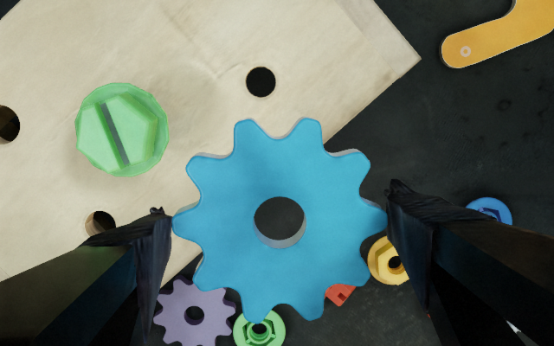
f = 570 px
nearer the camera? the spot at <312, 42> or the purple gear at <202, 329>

spot at <312, 42>

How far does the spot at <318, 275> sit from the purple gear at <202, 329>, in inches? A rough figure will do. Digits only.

10

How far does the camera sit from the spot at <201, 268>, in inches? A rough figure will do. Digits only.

6

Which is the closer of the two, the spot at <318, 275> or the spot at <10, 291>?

spot at <10, 291>

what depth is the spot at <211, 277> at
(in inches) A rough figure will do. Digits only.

6

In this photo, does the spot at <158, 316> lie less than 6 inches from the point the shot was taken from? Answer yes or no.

No.

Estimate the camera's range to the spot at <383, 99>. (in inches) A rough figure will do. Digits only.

14

